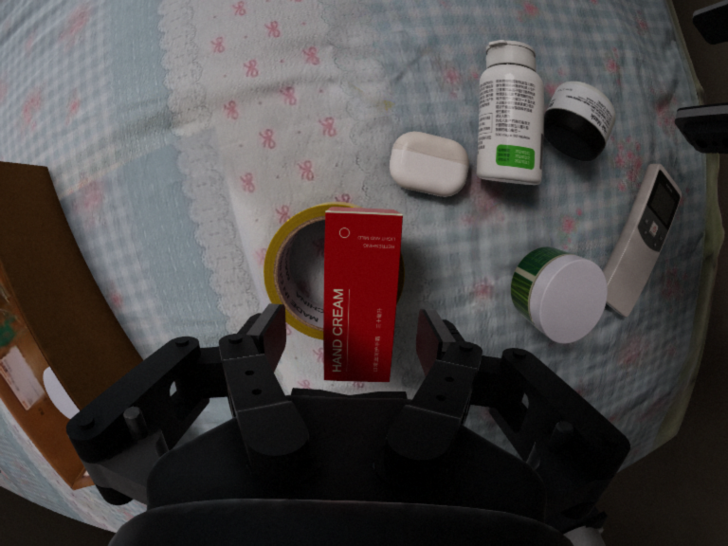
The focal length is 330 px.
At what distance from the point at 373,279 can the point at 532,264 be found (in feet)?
0.464

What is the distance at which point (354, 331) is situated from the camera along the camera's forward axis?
18.1 cm

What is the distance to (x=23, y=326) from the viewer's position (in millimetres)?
235

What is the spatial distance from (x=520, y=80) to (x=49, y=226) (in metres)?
0.408

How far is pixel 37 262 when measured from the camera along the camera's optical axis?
182 millimetres

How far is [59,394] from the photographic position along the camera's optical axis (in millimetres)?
226

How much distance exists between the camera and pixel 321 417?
0.072 m

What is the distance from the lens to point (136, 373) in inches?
3.05

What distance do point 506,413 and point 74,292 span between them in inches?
13.10

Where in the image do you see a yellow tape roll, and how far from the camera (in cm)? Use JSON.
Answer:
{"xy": [311, 311], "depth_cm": 24.0}

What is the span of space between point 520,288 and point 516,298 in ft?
0.043

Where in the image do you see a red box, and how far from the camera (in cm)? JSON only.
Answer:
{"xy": [346, 308], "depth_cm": 17.8}

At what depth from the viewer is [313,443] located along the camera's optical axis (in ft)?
0.208

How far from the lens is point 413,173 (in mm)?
217

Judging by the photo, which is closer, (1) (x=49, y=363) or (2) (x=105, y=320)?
(1) (x=49, y=363)

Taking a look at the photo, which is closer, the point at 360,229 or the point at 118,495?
the point at 118,495

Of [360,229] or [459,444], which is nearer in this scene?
[459,444]

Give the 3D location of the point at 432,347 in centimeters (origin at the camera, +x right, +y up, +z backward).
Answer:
(2.6, -2.9, -12.3)

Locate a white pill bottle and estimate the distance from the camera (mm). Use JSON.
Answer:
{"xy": [499, 106], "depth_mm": 187}

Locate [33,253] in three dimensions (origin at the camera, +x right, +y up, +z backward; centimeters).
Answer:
(-28.1, 1.6, -18.0)

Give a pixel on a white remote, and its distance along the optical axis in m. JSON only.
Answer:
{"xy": [652, 198], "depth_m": 0.224}
